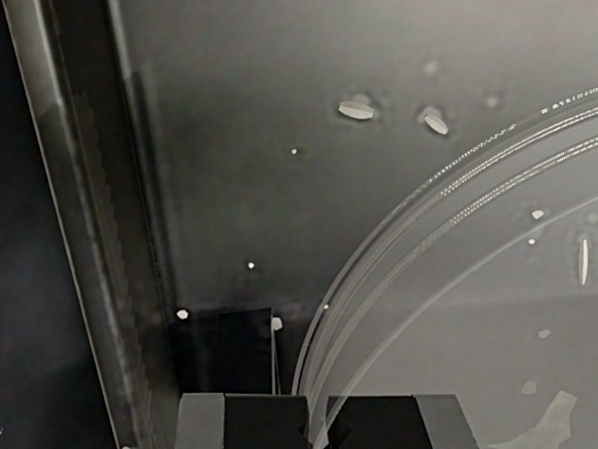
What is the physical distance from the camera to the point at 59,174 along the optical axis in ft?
0.556

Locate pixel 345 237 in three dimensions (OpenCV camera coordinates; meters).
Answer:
(0.014, 0.004, 0.221)

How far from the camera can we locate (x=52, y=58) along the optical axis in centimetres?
15.8

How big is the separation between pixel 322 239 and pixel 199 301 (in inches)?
1.79

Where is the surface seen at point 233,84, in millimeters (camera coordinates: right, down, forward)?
(-19, -39, 198)

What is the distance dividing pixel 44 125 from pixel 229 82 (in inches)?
2.17

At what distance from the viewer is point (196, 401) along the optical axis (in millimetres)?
76

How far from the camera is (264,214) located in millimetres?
215

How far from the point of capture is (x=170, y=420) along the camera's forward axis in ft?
0.765

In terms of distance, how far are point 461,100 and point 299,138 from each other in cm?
4.7

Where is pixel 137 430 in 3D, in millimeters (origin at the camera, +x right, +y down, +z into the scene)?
(-50, 63, 207)

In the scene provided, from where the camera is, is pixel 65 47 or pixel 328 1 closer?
pixel 65 47

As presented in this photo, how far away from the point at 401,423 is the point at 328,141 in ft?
0.459

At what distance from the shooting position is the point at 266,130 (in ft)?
0.670

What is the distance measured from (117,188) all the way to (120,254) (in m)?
0.019

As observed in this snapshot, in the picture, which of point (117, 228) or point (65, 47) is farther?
point (117, 228)

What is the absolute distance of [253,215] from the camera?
215mm

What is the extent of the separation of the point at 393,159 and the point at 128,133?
78mm

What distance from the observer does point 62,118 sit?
0.164 metres

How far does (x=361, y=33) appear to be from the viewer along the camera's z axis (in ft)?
0.639
